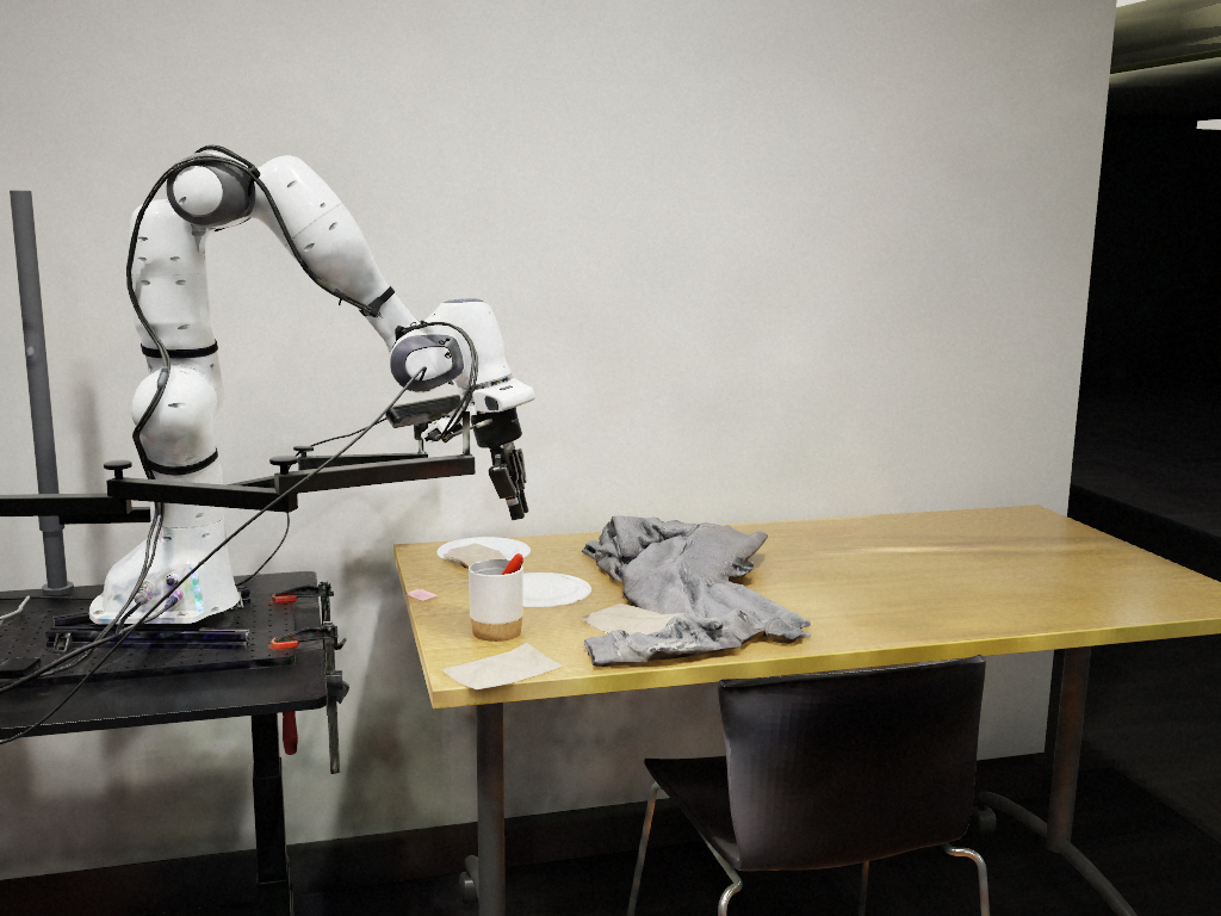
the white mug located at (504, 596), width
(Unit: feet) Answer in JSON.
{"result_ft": 0.3}
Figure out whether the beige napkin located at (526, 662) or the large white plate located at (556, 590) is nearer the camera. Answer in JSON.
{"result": "beige napkin"}
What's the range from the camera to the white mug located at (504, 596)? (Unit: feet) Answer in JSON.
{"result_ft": 6.2}
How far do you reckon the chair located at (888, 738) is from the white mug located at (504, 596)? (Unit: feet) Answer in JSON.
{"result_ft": 2.1}
